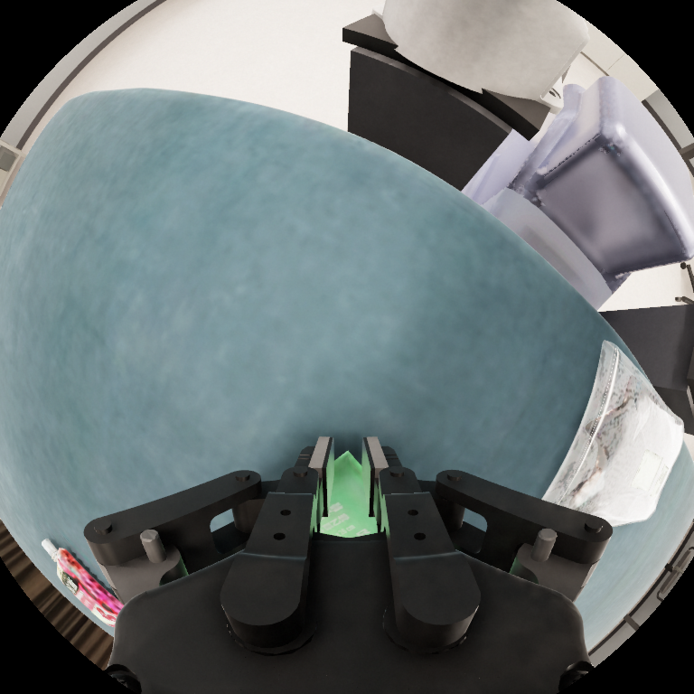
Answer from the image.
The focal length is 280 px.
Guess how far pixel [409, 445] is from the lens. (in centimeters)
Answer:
Approximately 13.9 cm.
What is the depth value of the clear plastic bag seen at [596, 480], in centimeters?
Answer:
Approximately 12.7 cm.
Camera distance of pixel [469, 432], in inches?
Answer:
Approximately 5.5 in.
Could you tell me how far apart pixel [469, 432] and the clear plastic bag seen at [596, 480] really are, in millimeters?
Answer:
Approximately 122 mm.
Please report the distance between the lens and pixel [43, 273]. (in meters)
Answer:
Approximately 0.129 m.
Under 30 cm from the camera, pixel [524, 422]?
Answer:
Yes.
